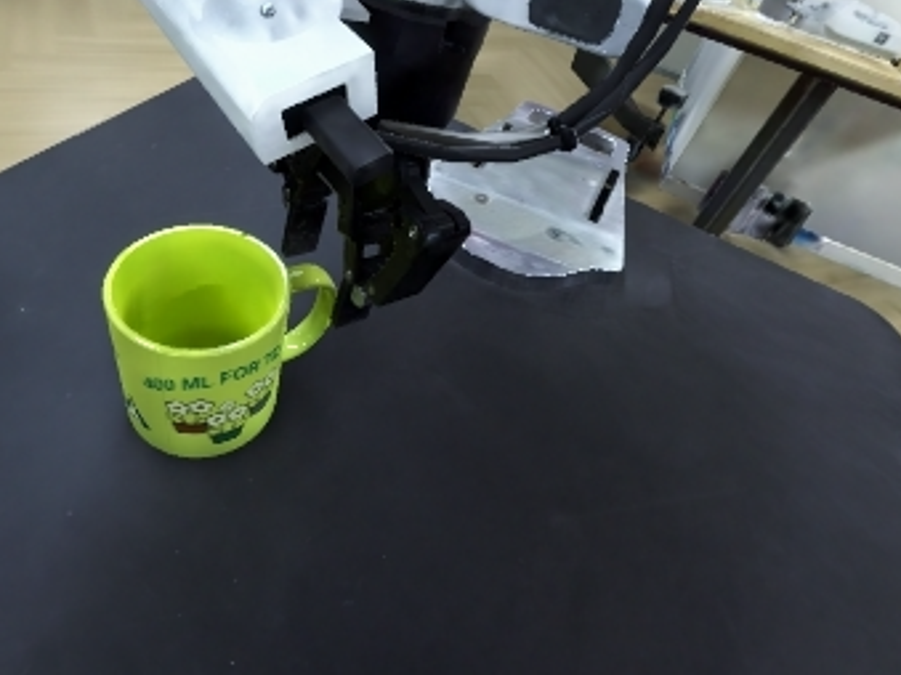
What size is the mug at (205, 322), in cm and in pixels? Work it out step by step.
Real size ≈ 12.1 cm
Edge pixels: (147, 441), (249, 236)
Size in the image = sqrt((249 - 147)^2 + (441 - 236)^2) = 229 px
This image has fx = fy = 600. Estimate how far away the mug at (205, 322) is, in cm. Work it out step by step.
Distance = focal length * real size / size in the image = 600 * 12.1 / 229 = 31.7 cm
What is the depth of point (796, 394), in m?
0.451
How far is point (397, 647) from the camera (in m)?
0.283
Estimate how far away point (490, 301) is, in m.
0.457
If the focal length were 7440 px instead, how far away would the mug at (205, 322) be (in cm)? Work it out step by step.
Distance = focal length * real size / size in the image = 7440 * 12.1 / 229 = 393.1 cm
